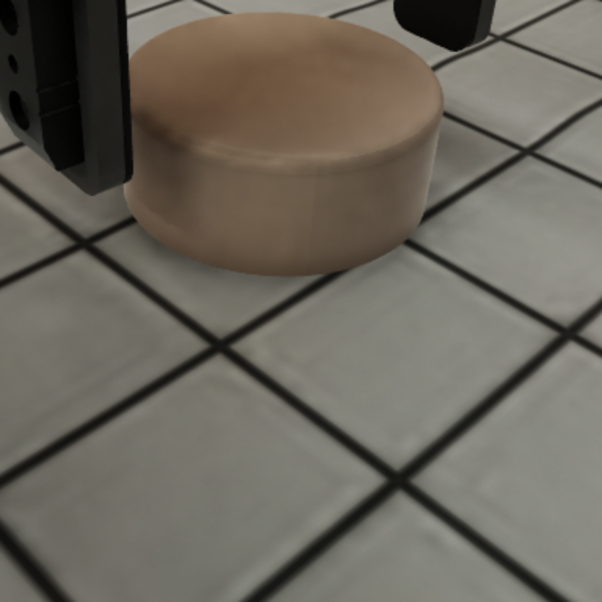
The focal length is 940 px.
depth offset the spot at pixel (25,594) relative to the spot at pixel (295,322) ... -0.04 m
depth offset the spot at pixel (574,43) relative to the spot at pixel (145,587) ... 0.14 m
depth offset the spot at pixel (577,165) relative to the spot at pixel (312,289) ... 0.04 m
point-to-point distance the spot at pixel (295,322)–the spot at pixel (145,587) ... 0.06 m
